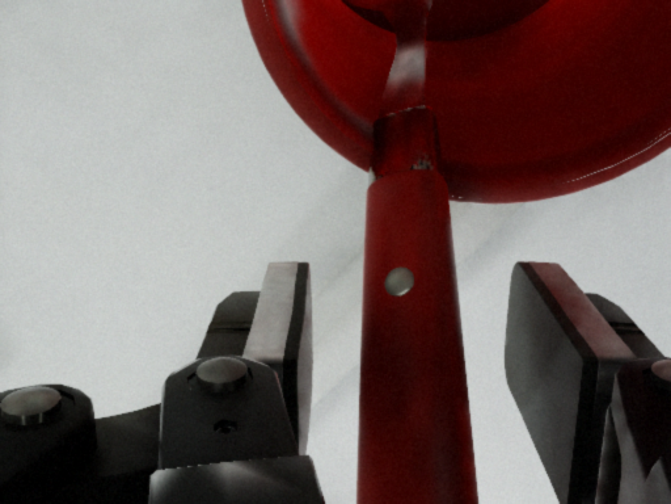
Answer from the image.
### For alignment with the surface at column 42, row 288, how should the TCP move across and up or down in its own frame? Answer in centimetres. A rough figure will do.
left 10 cm and down 4 cm

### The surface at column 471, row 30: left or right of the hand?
right

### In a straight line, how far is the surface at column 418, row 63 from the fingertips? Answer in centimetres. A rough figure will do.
5 cm

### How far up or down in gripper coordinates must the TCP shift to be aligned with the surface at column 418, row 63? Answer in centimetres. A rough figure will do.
up 4 cm

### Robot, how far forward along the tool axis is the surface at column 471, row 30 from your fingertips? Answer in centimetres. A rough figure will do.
9 cm

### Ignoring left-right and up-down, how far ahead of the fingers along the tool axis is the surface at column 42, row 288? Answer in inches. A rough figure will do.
4 in

